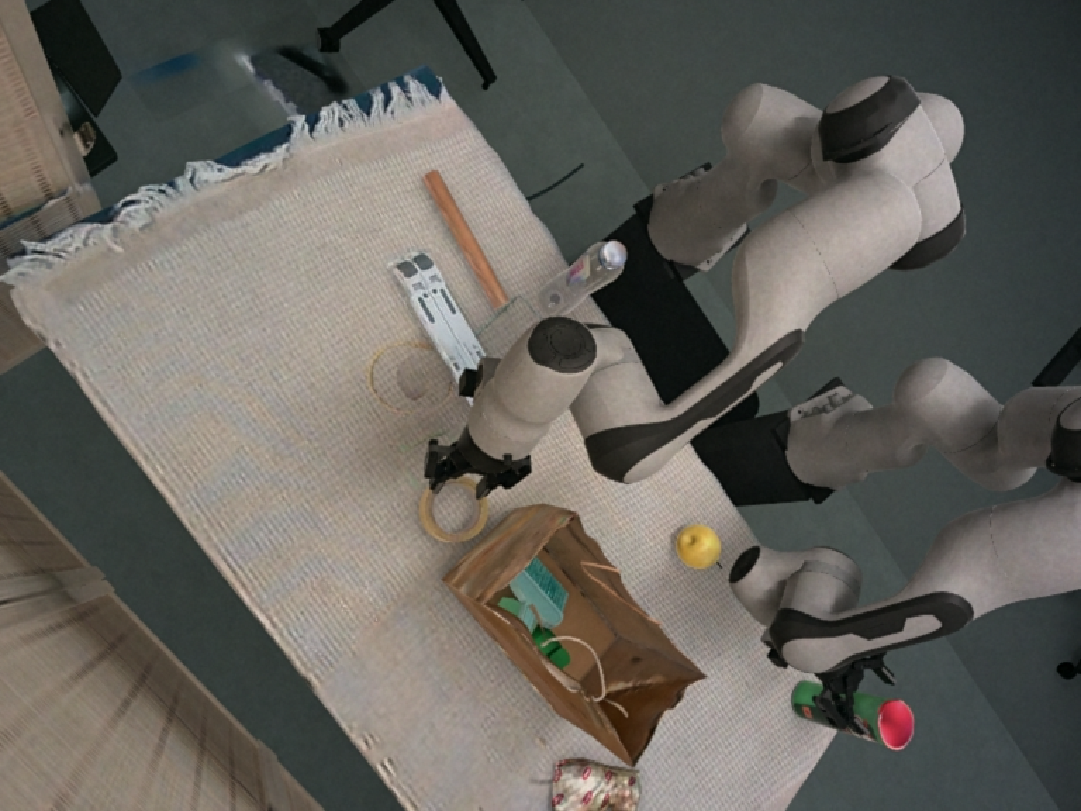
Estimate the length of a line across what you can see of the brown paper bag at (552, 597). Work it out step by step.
Actual span ≈ 34.9 cm
Endpoints: (493, 528), (659, 722)
Span in pixels = sqrt((659 - 493)^2 + (722 - 528)^2) = 255 px
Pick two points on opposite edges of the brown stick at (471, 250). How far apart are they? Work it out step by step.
Actual span ≈ 24.9 cm
Endpoints: (428, 172), (502, 305)
Span in pixels = sqrt((502 - 428)^2 + (305 - 172)^2) = 152 px
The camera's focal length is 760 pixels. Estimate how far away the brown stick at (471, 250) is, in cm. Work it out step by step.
Distance = focal length * actual span / span in pixels = 760 * 24.9 / 152 = 124.5 cm
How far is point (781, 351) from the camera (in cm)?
77.1
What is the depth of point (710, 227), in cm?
131.8
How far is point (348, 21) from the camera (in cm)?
195.2
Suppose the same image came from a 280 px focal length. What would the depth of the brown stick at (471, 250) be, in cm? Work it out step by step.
Distance = focal length * actual span / span in pixels = 280 * 24.9 / 152 = 45.9 cm
